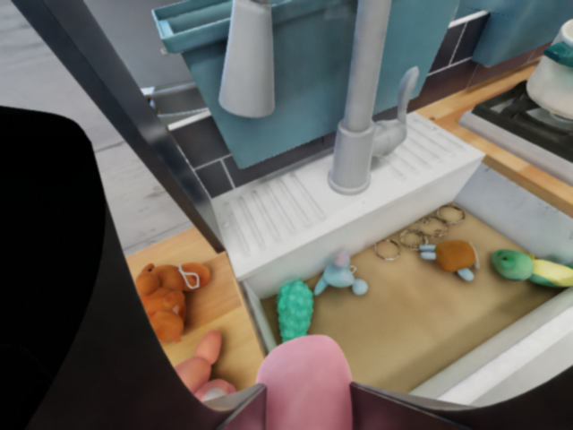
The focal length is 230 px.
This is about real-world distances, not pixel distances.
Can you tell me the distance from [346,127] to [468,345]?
0.825 ft

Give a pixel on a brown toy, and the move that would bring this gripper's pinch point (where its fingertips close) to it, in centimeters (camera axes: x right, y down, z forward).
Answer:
[462,257], offset (20.1, -2.5, 17.1)

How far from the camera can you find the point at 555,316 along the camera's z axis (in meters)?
0.18

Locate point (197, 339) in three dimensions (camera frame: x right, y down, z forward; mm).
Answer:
(-76, 106, 193)

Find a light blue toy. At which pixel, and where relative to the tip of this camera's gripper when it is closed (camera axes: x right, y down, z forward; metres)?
(338,279), offset (0.058, 0.005, 0.185)

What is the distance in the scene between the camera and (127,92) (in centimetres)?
14.3

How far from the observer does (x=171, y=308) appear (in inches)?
7.11

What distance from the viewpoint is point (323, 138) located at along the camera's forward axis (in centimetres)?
29.6

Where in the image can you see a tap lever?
(404, 95)

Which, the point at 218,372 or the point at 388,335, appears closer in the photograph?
the point at 218,372

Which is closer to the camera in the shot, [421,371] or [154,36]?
[421,371]

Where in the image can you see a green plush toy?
(541,275)

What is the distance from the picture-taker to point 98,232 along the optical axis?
1.5cm

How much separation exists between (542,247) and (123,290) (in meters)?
0.40

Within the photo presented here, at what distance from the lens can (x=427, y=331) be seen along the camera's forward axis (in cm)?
24.7

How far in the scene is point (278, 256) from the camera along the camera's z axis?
0.750 ft

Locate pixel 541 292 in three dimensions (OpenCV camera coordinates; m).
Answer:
(0.279, 0.085, 0.248)

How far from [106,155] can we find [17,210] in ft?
0.68

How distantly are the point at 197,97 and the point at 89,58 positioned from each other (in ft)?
2.53

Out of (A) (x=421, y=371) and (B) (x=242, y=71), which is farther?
(A) (x=421, y=371)

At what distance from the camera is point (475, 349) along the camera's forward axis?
22.2cm
